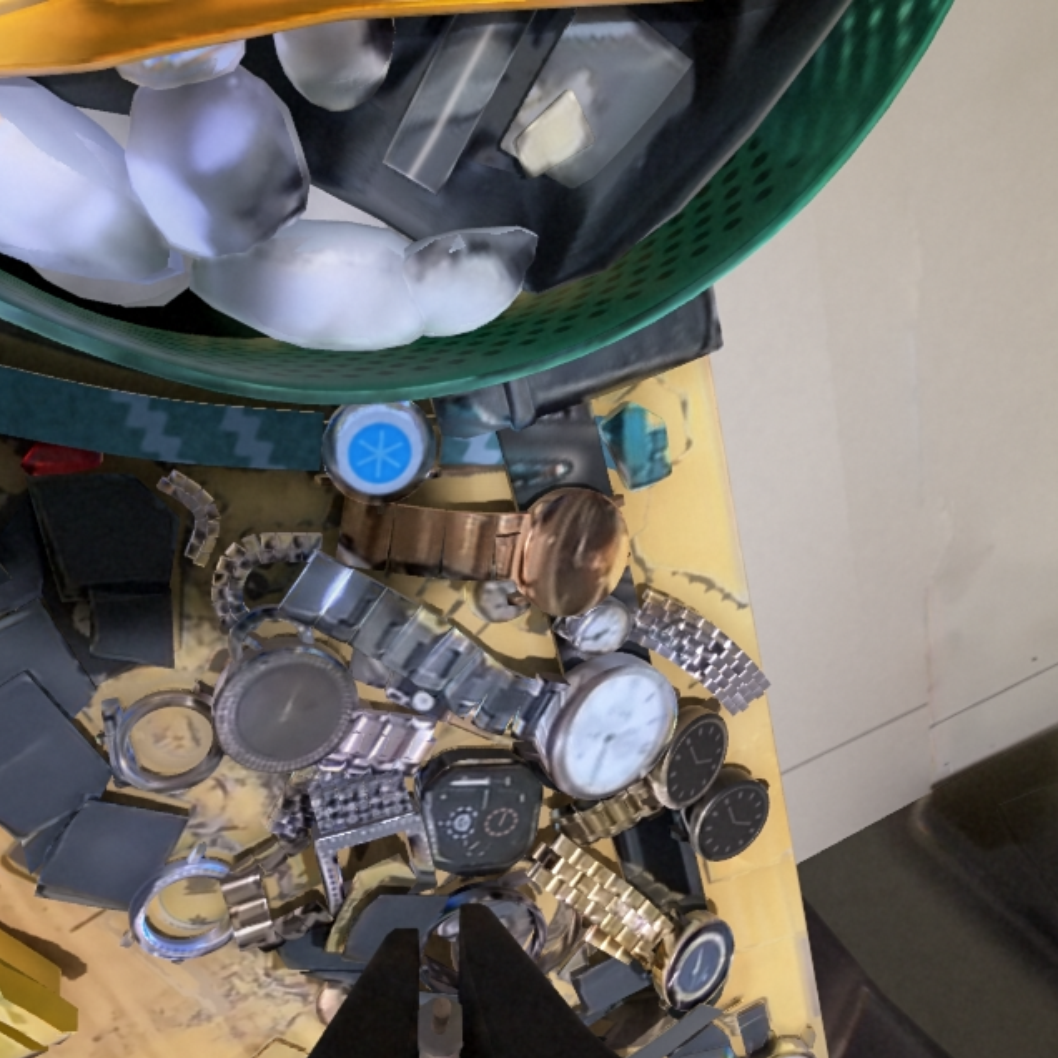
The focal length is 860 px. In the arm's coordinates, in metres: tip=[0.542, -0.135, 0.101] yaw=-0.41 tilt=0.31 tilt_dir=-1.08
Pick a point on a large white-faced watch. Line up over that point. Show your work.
Large white-faced watch: pixel (627, 702)
Where the gripper would land: (292, 485)
Error right in the image ≈ 0.097 m
Error up in the image ≈ -0.072 m
Image right, in the arm's axes = (cos(yaw), sin(yaw)) = (cos(-0.41), sin(-0.41)) = (0.917, -0.399)
Image up, in the arm's axes = (-sin(yaw), cos(yaw)) = (0.399, 0.917)
Move = error right * image right + error up * image up = 0.097 * (0.917, -0.399) + (-0.072) * (0.399, 0.917) = (0.060, -0.105) m
Target = tip + move = (0.542, -0.135) + (0.060, -0.105) = (0.602, -0.240) m
Length of the move = sqrt(0.060^2 + (-0.105)^2) = 0.121 m
Lined up before the move (within 0.02 m)? 0.121 >= 0.02, so no
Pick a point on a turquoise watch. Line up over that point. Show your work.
Turquoise watch: pixel (45, 410)
Where the gripper would land: (292, 485)
Error right in the image ≈ -0.056 m
Error up in the image ≈ 0.028 m
Image right, in the arm's axes = (cos(yaw), sin(yaw)) = (cos(-0.41), sin(-0.41)) = (0.917, -0.399)
Image up, in the arm's axes = (-sin(yaw), cos(yaw)) = (0.399, 0.917)
Move = error right * image right + error up * image up = -0.056 * (0.917, -0.399) + 0.028 * (0.399, 0.917) = (-0.040, 0.048) m
Target = tip + move = (0.542, -0.135) + (-0.040, 0.048) = (0.502, -0.087) m
Length of the move = sqrt((-0.040)^2 + 0.048^2) = 0.062 m
Lined up before the move (within 0.02 m)? 0.062 >= 0.02, so no
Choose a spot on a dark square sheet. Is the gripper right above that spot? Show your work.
Dark square sheet: pixel (84, 854)
Where the gripper would land: (292, 485)
Error right in the image ≈ -0.069 m
Error up in the image ≈ -0.108 m
Image right, in the arm's axes = (cos(yaw), sin(yaw)) = (cos(-0.41), sin(-0.41)) = (0.917, -0.399)
Image up, in the arm's axes = (-sin(yaw), cos(yaw)) = (0.399, 0.917)
Move = error right * image right + error up * image up = -0.069 * (0.917, -0.399) + (-0.108) * (0.399, 0.917) = (-0.106, -0.072) m
Target = tip + move = (0.542, -0.135) + (-0.106, -0.072) = (0.436, -0.207) m
Length of the move = sqrt((-0.106)^2 + (-0.072)^2) = 0.128 m
Lined up (within 0.02 m)? 0.128 >= 0.02, so no
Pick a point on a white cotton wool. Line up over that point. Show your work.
White cotton wool: pixel (158, 168)
Where the gripper would land: (292, 485)
Error right in the image ≈ -0.023 m
Error up in the image ≈ 0.080 m
Image right, in the arm's axes = (cos(yaw), sin(yaw)) = (cos(-0.41), sin(-0.41)) = (0.917, -0.399)
Image up, in the arm's axes = (-sin(yaw), cos(yaw)) = (0.399, 0.917)
Move = error right * image right + error up * image up = -0.023 * (0.917, -0.399) + 0.080 * (0.399, 0.917) = (0.011, 0.083) m
Target = tip + move = (0.542, -0.135) + (0.011, 0.083) = (0.553, -0.052) m
Length of the move = sqrt(0.011^2 + 0.083^2) = 0.084 m
Lined up before the move (within 0.02 m)? 0.084 >= 0.02, so no
